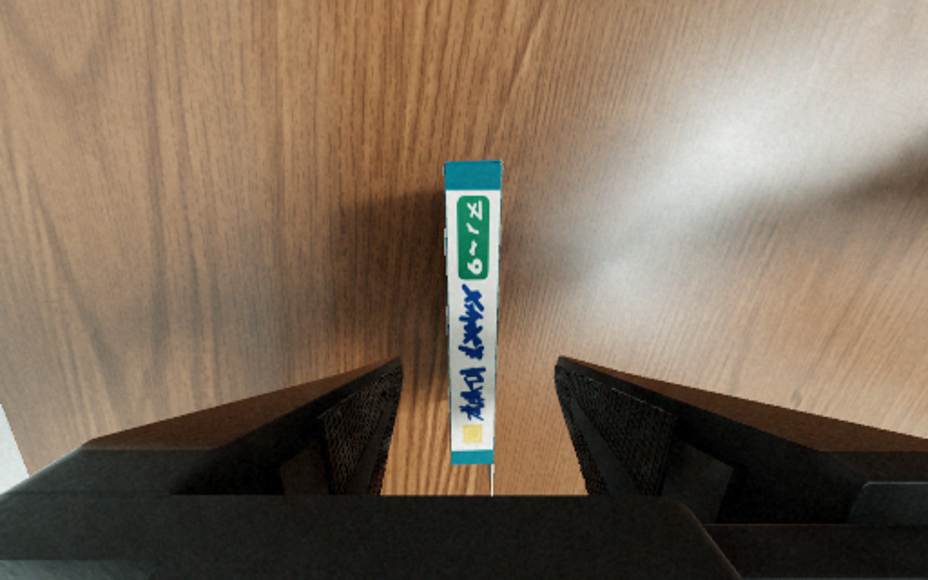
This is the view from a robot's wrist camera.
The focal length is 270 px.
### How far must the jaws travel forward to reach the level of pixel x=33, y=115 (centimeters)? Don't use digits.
Eight centimetres

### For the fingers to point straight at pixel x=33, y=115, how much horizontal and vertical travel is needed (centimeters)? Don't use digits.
Left twenty-five centimetres; up eleven centimetres

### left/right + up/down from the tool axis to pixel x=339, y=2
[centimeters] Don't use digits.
Left seven centimetres; up seventeen centimetres

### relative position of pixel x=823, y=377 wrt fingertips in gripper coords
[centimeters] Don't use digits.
Right twenty-eight centimetres; down six centimetres; forward nine centimetres

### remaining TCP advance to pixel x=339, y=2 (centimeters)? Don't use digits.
Nine centimetres

